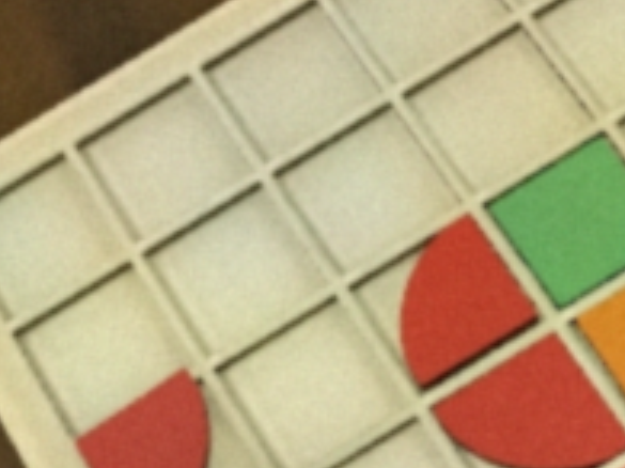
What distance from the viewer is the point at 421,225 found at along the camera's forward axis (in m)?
0.407

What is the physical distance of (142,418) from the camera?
1.299 feet

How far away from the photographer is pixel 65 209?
0.425 m

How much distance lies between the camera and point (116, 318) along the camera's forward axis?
412 mm

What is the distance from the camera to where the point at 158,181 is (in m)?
0.424

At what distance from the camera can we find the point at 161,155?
426 millimetres

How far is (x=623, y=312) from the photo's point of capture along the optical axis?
0.388 metres

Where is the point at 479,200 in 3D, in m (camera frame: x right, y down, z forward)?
(0.031, -0.006, 0.404)

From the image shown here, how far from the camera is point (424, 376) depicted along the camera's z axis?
390 millimetres

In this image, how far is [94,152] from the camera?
1.409 ft

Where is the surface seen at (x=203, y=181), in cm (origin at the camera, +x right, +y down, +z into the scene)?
(-2.1, -1.0, 42.1)
